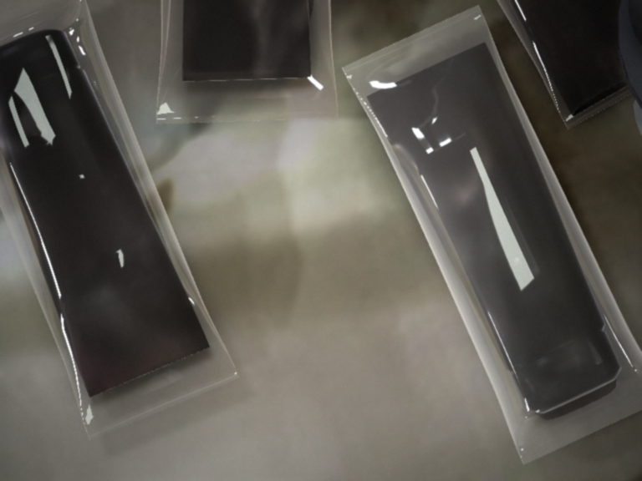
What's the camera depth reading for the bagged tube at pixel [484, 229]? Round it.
0.78 metres
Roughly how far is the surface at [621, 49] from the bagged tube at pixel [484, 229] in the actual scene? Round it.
0.23 metres
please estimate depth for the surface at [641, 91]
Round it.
0.55 metres
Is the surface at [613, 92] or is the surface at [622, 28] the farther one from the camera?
the surface at [613, 92]
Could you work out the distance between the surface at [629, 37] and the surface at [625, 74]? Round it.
0.01 metres
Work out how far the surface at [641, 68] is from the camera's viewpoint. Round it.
0.55 metres
